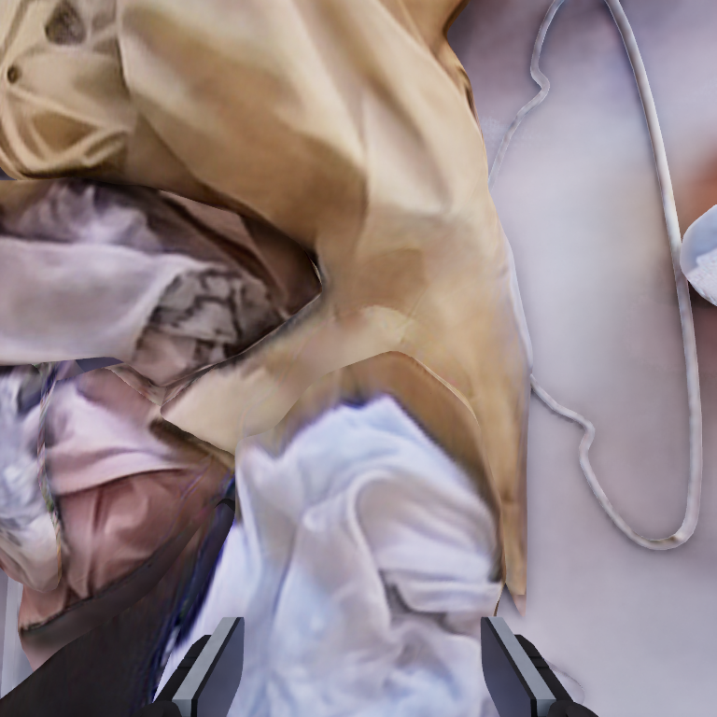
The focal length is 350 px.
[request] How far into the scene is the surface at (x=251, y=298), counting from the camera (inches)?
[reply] ~7.0in
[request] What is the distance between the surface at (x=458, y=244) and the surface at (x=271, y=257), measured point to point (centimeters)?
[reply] ~9.1cm
